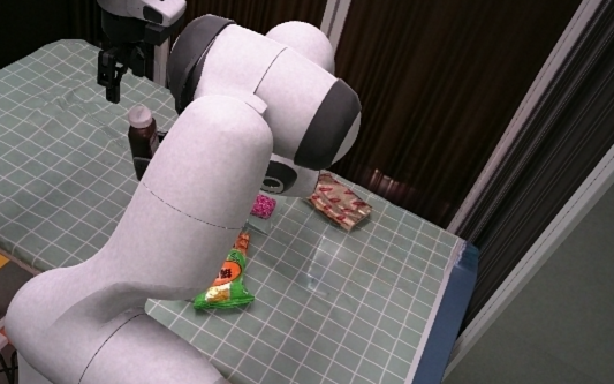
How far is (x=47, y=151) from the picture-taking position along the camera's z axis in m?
1.263

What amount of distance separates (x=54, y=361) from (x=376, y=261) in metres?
0.803

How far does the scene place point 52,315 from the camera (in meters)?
0.565

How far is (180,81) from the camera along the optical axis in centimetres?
57.9

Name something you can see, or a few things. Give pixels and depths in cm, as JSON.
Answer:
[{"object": "dark brown bottle", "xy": [148, 137], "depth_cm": 105.3}]

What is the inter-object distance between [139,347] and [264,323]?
0.534m

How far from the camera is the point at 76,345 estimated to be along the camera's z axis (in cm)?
55.9

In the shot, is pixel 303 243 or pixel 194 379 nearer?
pixel 194 379

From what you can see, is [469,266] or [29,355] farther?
[469,266]

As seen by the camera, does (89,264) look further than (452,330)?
No

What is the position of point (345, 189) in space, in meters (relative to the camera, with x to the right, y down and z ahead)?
(0.090, -0.005, 1.353)

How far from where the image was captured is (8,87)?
4.522ft

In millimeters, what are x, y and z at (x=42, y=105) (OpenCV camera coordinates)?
(-617, -201, 1350)

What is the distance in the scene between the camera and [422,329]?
3.800ft

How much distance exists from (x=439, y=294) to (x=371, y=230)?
213mm

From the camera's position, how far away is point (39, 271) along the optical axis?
42.03 inches

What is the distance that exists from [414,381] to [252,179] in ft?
2.276

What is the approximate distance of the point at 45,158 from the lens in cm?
124.8
